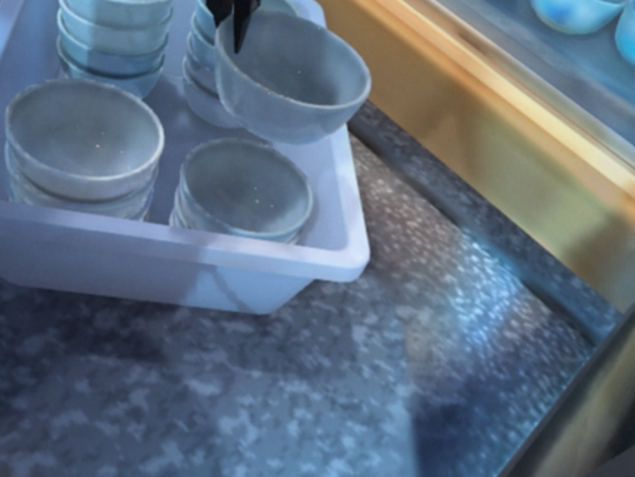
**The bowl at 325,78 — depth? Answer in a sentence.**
The bowl at 325,78 sits about 487 millimetres away.

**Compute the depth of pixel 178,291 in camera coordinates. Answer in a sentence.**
The camera is 527 millimetres from pixel 178,291.

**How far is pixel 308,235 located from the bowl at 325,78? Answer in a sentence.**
The distance is about 146 millimetres.

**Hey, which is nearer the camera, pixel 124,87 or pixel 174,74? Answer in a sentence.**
That would be pixel 124,87.

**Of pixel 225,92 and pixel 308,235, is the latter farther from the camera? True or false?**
true

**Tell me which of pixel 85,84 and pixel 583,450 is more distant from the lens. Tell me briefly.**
Pixel 85,84, I'd say.

